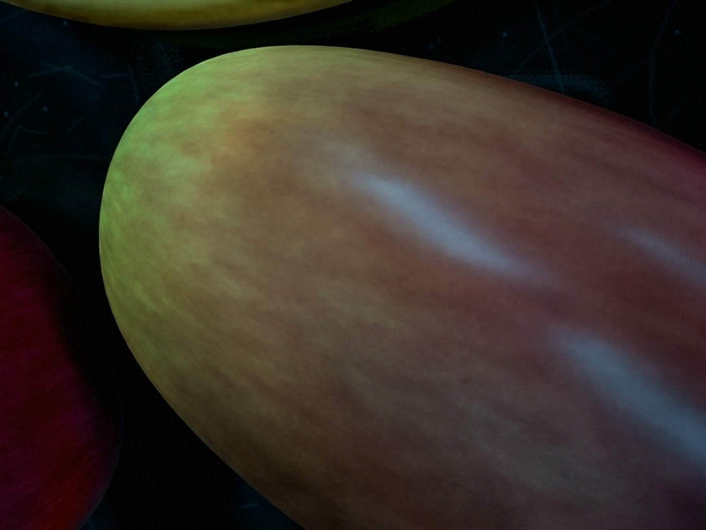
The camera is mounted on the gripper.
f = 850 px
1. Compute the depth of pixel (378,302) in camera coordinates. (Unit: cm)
8.4 cm
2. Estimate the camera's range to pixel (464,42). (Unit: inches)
5.4 in
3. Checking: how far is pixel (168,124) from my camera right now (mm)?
97 mm
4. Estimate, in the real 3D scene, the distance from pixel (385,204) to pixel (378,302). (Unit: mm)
10 mm
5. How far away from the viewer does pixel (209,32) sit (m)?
0.143 m
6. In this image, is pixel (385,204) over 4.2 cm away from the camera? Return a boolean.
True
